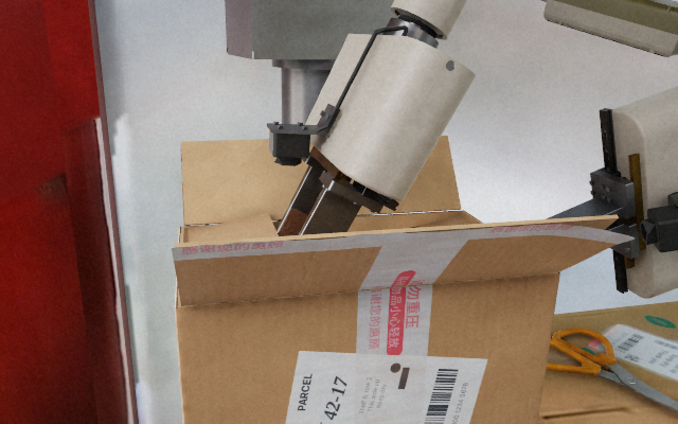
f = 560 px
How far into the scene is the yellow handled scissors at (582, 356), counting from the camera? ~59.8 centimeters.
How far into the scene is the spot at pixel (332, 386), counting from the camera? ~35.2 centimeters.
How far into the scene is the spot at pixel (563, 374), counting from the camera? ~57.8 centimeters.
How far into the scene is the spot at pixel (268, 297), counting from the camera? ~32.1 centimeters.
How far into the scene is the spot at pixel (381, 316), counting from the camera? ~34.6 centimeters.
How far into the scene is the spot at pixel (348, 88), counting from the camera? ~35.1 centimeters.
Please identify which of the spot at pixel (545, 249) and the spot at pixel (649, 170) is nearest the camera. The spot at pixel (545, 249).
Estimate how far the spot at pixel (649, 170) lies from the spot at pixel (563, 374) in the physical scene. ~27.9 centimeters.
